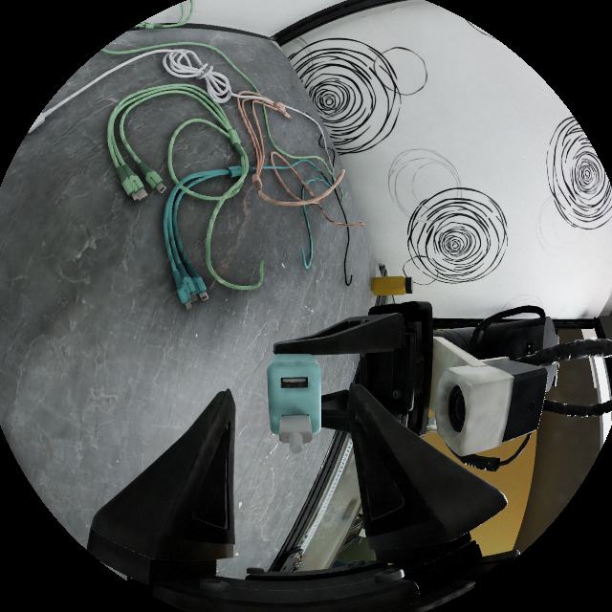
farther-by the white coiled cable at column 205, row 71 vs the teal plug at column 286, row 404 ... 0.03 meters
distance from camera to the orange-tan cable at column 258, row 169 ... 0.23 meters
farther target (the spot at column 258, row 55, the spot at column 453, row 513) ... the spot at column 258, row 55
